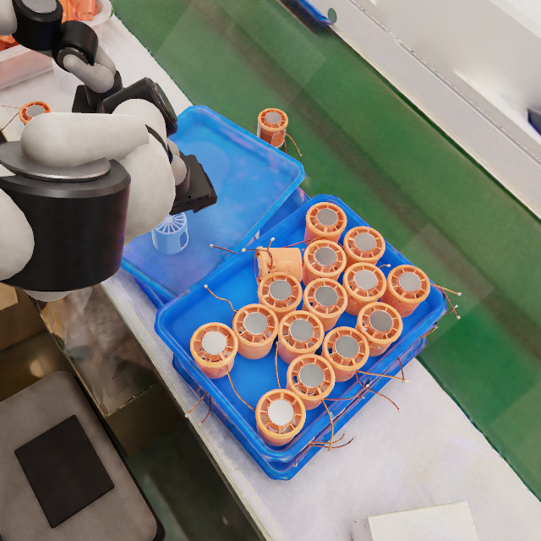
In this picture, how far from the camera is the clear housing located at <161, 243>? [cm] Answer: 84.0
Tell me which of the point at <6, 268> and the point at <259, 143> sits nearer to the lens. Answer: point at <6, 268>
Give the depth of the point at <59, 415> relative to the camera. [cm] Answer: 131.0
What's the z-distance of the point at <3, 341> from the camera? [cm] Answer: 156.1
Nearer to camera: the point at <204, 75>, or the point at <218, 368>? Answer: point at <218, 368>
camera to the point at <41, 508> distance pls
[cm] Answer: 120.2
